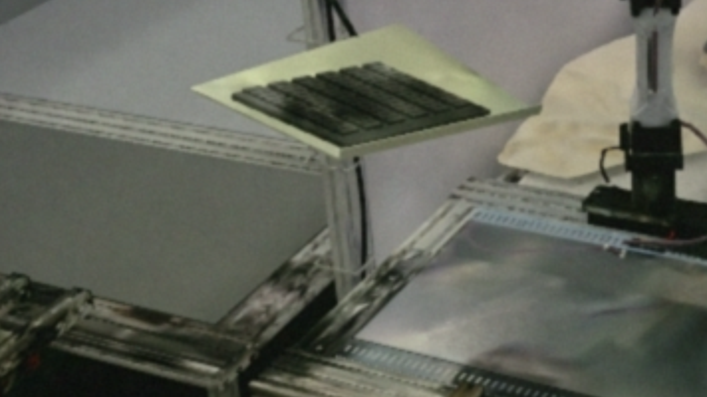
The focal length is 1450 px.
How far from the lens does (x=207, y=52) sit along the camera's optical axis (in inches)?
111.09

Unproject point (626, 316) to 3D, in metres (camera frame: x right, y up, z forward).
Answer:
(0.351, -0.152, 1.848)

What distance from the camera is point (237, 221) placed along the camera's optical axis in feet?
7.188

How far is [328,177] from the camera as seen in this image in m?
1.972

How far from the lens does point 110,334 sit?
6.401 feet

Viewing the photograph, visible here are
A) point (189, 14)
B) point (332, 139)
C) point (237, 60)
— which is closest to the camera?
point (332, 139)

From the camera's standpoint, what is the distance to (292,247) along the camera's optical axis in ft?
6.898

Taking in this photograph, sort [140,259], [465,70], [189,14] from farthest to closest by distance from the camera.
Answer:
1. [189,14]
2. [140,259]
3. [465,70]

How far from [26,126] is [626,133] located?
1121 mm

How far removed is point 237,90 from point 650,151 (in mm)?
672

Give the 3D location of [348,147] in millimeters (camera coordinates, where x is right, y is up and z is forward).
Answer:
(-5, 54, 1536)

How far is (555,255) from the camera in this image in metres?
2.004

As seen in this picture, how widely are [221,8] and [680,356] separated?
5.117 feet

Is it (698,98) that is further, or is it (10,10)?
(10,10)

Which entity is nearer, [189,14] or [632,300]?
[632,300]

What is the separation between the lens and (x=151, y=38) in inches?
114.92

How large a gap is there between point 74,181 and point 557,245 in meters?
0.816

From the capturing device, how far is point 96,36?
2.960 metres

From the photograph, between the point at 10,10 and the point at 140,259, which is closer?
the point at 140,259

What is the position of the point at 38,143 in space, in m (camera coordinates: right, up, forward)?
(-0.536, 0.094, 2.517)

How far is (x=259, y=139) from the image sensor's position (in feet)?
8.020

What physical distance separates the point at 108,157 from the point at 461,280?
747 mm

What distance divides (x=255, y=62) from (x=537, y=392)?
1203 mm
